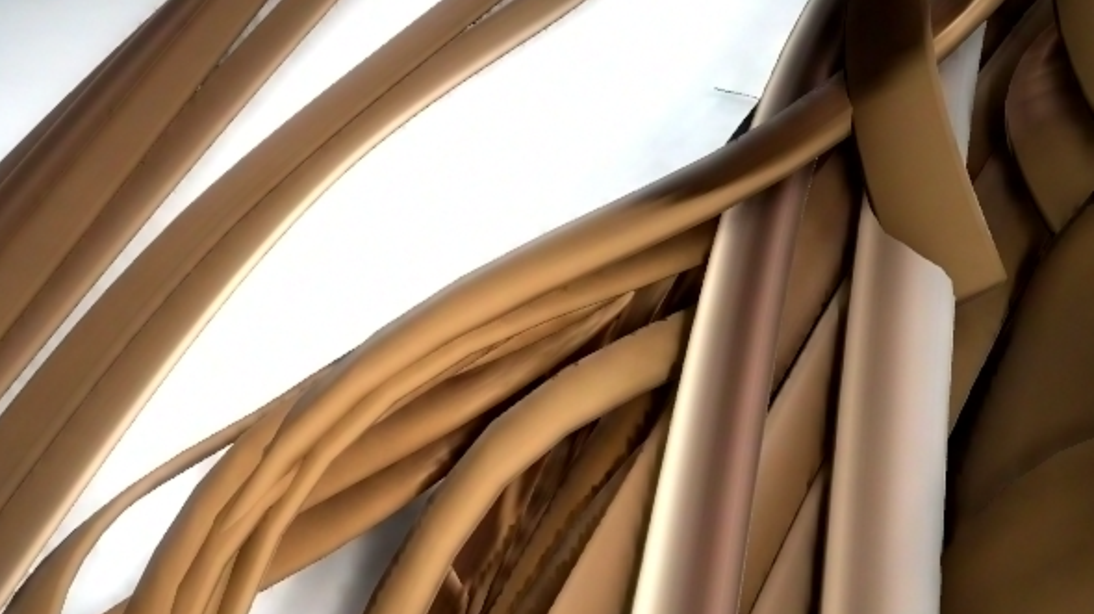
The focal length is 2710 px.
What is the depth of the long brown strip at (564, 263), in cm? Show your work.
Real size ~ 13.3 cm
Opposite edges: (265, 452), (845, 87)
Apparent size = sqrt((845 - 265)**2 + (452 - 87)**2) = 685 px
Depth = focal length * real size / apparent size = 2710 * 13.3 / 685 = 52.6 cm
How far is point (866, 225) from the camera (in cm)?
49.8
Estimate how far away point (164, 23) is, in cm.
82.1
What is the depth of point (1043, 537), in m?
0.407
